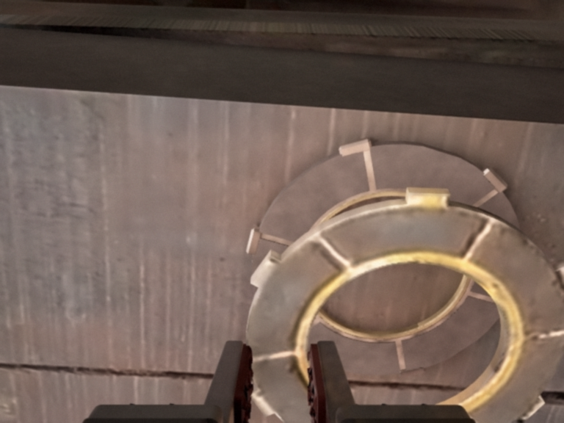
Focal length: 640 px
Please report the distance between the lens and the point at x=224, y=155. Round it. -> approx. 21 cm
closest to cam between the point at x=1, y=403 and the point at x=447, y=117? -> the point at x=447, y=117
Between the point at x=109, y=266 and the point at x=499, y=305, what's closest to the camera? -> the point at x=499, y=305
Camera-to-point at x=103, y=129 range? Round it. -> approx. 21 cm
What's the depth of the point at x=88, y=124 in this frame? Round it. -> approx. 21 cm
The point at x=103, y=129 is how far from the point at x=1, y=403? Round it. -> approx. 13 cm
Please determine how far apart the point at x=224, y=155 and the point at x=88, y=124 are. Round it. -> approx. 5 cm
